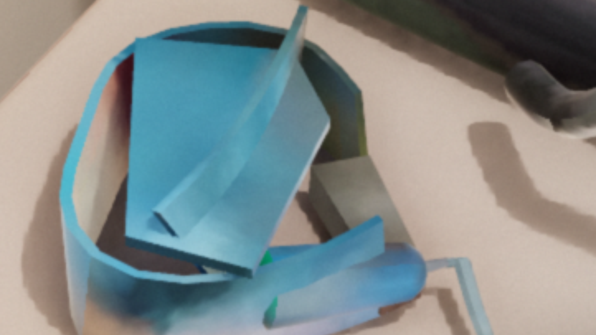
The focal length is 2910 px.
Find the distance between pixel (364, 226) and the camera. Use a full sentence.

The range from the camera to pixel (364, 226) is 41.0 centimeters.

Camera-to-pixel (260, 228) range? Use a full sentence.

Relative to the camera, pixel (260, 228) sits at a depth of 40.4 centimeters.

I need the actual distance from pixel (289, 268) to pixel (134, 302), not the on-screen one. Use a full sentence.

Going straight from pixel (289, 268) to pixel (134, 302) covers 2.2 centimeters.

